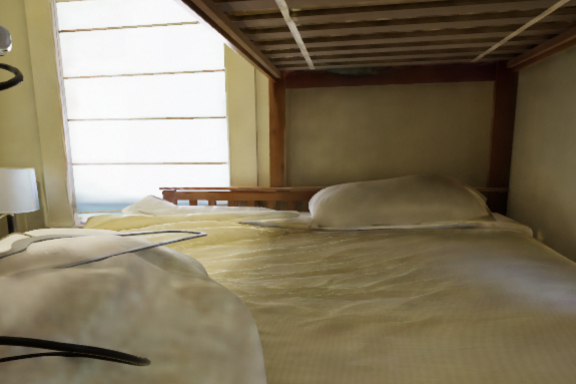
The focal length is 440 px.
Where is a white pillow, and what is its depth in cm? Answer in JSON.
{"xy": [356, 212], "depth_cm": 165.2}
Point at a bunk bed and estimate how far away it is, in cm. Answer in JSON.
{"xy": [476, 52], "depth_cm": 161.5}
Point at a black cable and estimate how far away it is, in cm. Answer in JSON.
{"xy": [11, 341], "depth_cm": 20.7}
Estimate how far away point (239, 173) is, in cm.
224.0
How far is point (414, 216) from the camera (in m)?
1.584
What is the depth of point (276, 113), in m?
2.045
